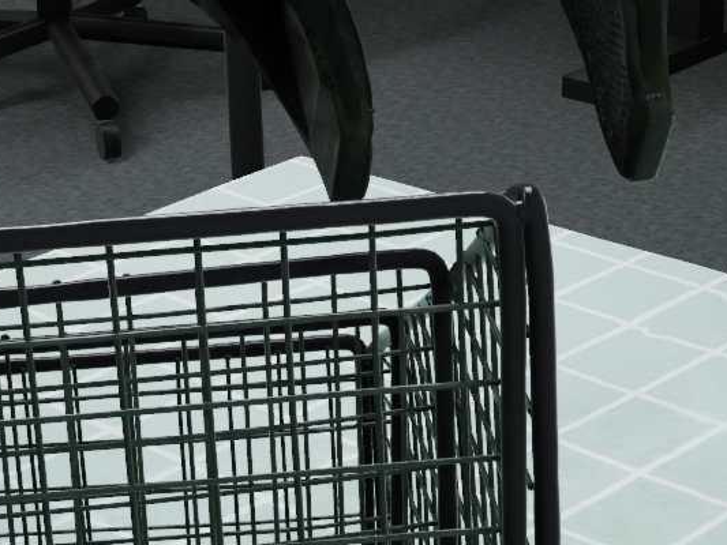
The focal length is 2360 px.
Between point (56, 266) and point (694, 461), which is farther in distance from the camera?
point (56, 266)

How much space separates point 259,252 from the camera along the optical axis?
97.3 centimetres

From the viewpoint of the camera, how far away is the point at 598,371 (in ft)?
2.81

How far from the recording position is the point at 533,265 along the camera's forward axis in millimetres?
346

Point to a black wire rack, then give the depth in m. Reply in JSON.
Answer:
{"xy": [510, 213], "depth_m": 0.343}

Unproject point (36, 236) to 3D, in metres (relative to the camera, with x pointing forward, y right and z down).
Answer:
(0.336, -0.047, -0.005)

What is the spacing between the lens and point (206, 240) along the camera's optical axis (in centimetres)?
98.7

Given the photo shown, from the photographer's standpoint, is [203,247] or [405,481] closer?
[203,247]

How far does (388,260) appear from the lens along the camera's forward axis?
436 millimetres

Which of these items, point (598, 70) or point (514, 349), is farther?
point (598, 70)

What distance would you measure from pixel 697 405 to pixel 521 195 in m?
0.49

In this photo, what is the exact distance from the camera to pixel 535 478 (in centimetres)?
36.1

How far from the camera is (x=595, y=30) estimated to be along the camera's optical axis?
442 mm

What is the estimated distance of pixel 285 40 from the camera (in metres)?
0.44

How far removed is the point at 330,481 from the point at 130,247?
539 millimetres

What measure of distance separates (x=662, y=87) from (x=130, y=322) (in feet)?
0.35

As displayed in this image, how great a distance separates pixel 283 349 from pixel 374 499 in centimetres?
5.0

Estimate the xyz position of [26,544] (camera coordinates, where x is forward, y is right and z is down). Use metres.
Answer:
(0.535, -0.076, 0.062)
